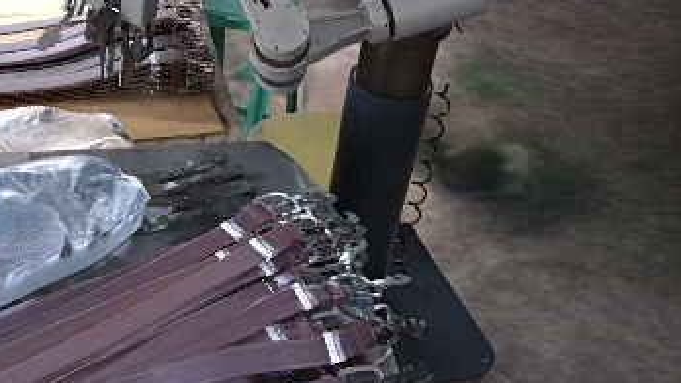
[request] The spot at pixel <6, 311> is how far from the camera?
[reply] 1.02 meters.
[request] Quick one: depth of the spot at pixel <349, 235>?
[reply] 1.19 meters from the camera.
[request] How far away does the spot at pixel <441, 299> sit from the point where this was shot?
[reply] It's roughly 2.06 meters from the lens.
[request] I need the actual distance from the spot at pixel <349, 235> to the spot at pixel <114, 194>, not the on-screen one.
[reply] approx 0.31 meters
[request] Does the spot at pixel <147, 118> fall at a range of less than 0.68 meters from the camera?
[reply] no
